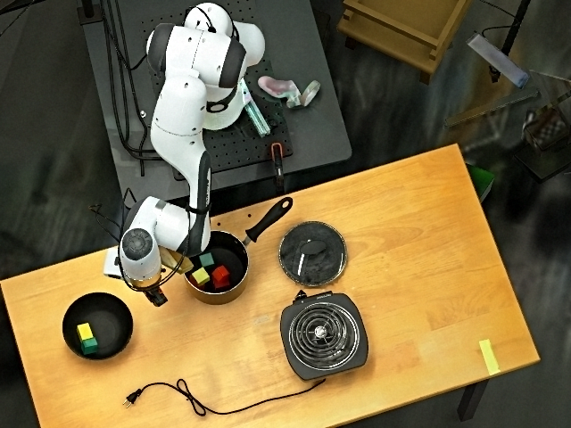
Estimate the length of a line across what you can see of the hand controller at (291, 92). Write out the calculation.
True size: about 13.2 cm
Edge pixels: (264, 90), (315, 95)
Size in pixels = sqrt((315 - 264)^2 + (95 - 90)^2) = 51 px
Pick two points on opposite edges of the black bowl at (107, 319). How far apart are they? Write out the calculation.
True size: about 16.9 cm
Edge pixels: (62, 326), (132, 326)
Size in pixels = 132 - 62 = 70 px
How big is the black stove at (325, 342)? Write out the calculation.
True size: about 20.6 cm
Edge pixels: (313, 295), (334, 376)
Size in pixels = sqrt((334 - 313)^2 + (376 - 295)^2) = 84 px
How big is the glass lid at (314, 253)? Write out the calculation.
True size: about 17.0 cm
Edge pixels: (278, 253), (347, 253)
Size in pixels = 347 - 278 = 69 px
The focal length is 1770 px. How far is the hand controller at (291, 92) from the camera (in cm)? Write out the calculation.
Distance from the camera = focal length * true size / size in pixels = 1770 * 13.2 / 51 = 458.1 cm
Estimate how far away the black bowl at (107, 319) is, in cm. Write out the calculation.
Distance from the camera = focal length * true size / size in pixels = 1770 * 16.9 / 70 = 427.3 cm
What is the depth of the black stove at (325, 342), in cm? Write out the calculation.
Distance from the camera = focal length * true size / size in pixels = 1770 * 20.6 / 84 = 434.1 cm
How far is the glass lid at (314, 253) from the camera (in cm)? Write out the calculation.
Distance from the camera = focal length * true size / size in pixels = 1770 * 17.0 / 69 = 436.1 cm
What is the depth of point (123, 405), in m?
4.256
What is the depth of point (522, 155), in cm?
522.1
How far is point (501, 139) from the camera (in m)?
5.286
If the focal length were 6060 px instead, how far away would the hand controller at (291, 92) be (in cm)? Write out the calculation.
Distance from the camera = focal length * true size / size in pixels = 6060 * 13.2 / 51 = 1568.5 cm
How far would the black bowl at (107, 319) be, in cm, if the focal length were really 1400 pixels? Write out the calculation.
Distance from the camera = focal length * true size / size in pixels = 1400 * 16.9 / 70 = 338.0 cm
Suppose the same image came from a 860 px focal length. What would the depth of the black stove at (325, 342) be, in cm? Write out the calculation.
Distance from the camera = focal length * true size / size in pixels = 860 * 20.6 / 84 = 210.9 cm
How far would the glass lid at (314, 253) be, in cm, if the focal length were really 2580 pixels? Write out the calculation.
Distance from the camera = focal length * true size / size in pixels = 2580 * 17.0 / 69 = 635.7 cm
